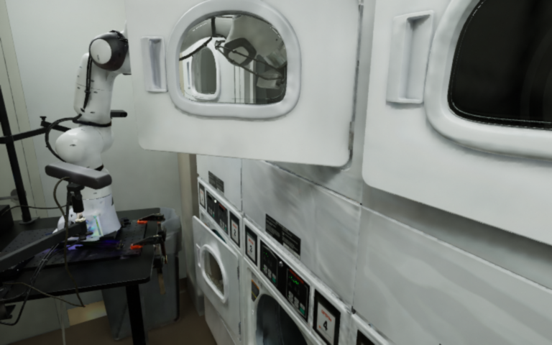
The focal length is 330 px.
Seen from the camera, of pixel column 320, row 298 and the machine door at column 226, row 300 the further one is the machine door at column 226, row 300.
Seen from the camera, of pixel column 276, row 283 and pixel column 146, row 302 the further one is pixel column 146, row 302.
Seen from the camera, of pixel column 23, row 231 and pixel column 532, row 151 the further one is pixel column 23, row 231.
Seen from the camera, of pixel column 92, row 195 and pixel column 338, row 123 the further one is pixel column 92, row 195.
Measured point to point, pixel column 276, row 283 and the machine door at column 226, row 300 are 60.5cm apart.
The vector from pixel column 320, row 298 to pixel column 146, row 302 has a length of 169.0cm.
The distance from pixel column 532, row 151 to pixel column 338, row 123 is 39.1cm.
